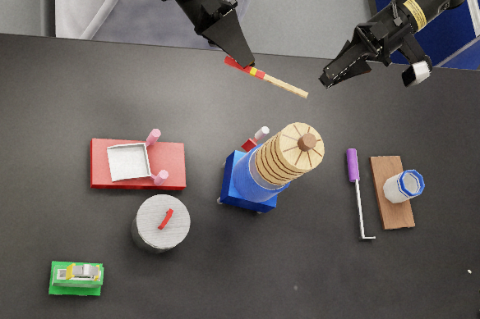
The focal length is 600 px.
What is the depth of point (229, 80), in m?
1.14
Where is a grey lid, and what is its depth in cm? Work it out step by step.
Location: (167, 213)
Edge pixels: (136, 221), (189, 221)
Size in pixels = 189 − 136 = 53 px
True size ≈ 8.5 cm
Distance from the camera = focal length × true size ÷ size in pixels = 600 × 8.5 ÷ 53 = 96.2 cm
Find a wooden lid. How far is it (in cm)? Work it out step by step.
Location: (297, 152)
Edge pixels: (282, 129), (314, 167)
Size in pixels = √((314 − 282)² + (167 − 129)²) = 50 px
True size ≈ 7.2 cm
Distance from the camera = focal length × true size ÷ size in pixels = 600 × 7.2 ÷ 50 = 86.4 cm
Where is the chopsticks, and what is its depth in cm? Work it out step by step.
Location: (268, 78)
Edge pixels: (224, 59), (307, 95)
Size in pixels = √((307 − 224)² + (95 − 59)²) = 90 px
True size ≈ 13.0 cm
Distance from the camera = focal length × true size ÷ size in pixels = 600 × 13.0 ÷ 90 = 86.7 cm
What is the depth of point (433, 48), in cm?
199.9
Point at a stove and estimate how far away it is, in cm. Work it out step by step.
Location: (237, 183)
Edge pixels: (232, 152), (276, 205)
Size in pixels = √((276 − 232)² + (205 − 152)²) = 69 px
True size ≈ 11.9 cm
Distance from the camera = focal length × true size ÷ size in pixels = 600 × 11.9 ÷ 69 = 103.5 cm
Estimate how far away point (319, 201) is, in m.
1.14
